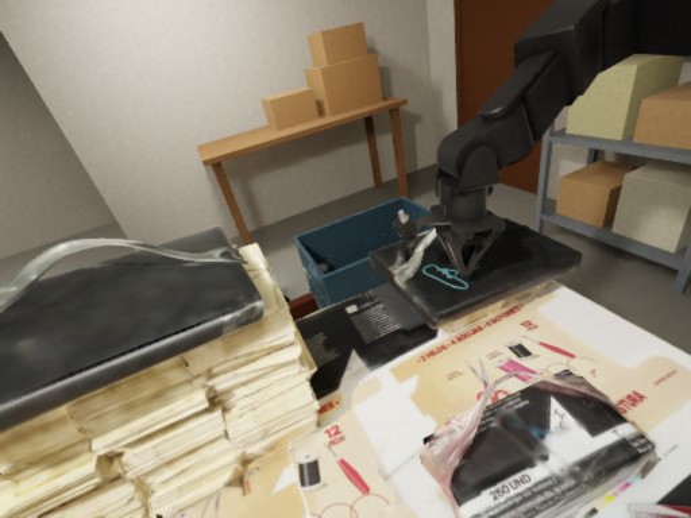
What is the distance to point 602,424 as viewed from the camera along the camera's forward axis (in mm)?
388

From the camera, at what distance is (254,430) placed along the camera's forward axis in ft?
1.443

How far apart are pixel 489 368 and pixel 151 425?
0.460 metres

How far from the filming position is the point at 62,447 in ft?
1.114

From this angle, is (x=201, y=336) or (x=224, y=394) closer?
(x=201, y=336)

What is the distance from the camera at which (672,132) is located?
1.527 meters

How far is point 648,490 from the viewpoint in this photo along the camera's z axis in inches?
14.82

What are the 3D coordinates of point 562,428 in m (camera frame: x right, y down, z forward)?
(0.244, 0.191, 0.391)

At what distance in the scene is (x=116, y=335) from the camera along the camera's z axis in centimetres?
29.8

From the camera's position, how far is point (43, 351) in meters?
0.293

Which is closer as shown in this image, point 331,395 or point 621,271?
point 331,395

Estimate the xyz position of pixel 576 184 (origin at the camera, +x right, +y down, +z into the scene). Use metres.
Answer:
(1.347, -0.436, 2.023)

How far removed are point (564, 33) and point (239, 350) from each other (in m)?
0.556

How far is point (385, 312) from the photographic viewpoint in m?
0.685

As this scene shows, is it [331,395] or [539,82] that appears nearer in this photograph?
[539,82]

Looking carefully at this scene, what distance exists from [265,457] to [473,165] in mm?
479

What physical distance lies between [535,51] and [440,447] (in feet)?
1.746
